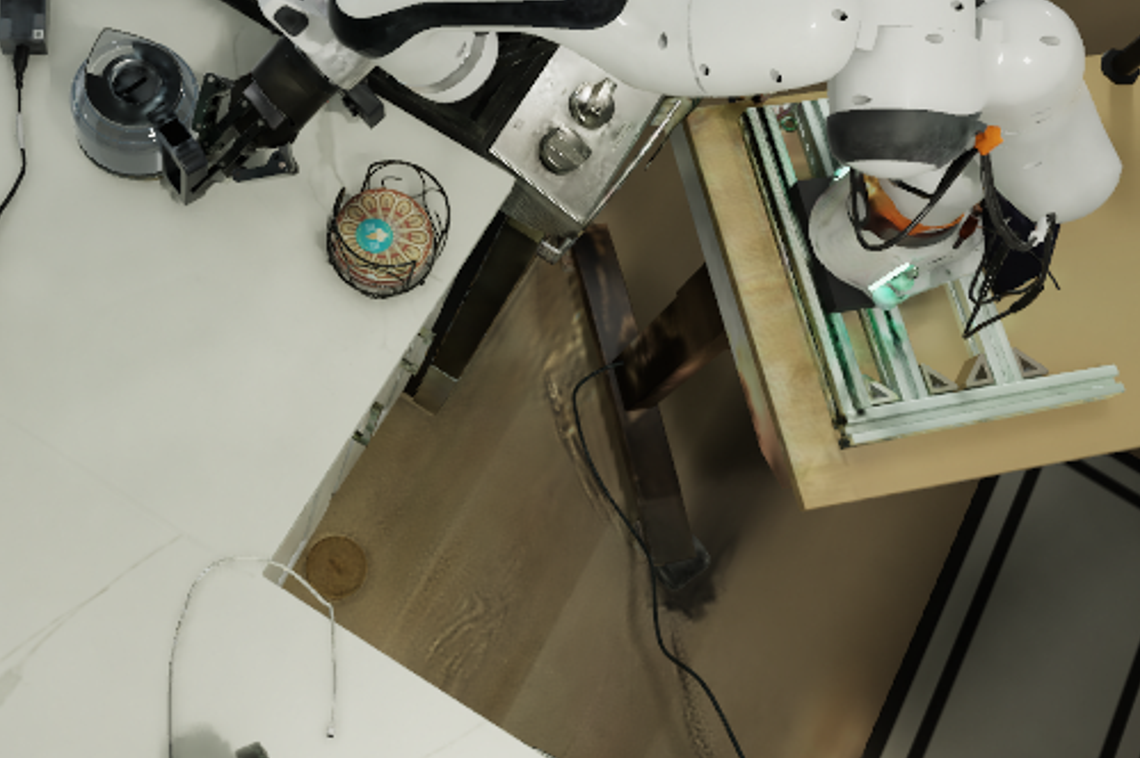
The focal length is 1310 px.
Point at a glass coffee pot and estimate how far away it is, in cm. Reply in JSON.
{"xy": [140, 94], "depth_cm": 128.0}
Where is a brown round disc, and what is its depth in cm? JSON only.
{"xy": [330, 578], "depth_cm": 213.1}
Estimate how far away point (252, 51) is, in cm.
142.9
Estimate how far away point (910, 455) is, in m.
1.586
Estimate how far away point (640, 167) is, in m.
2.492
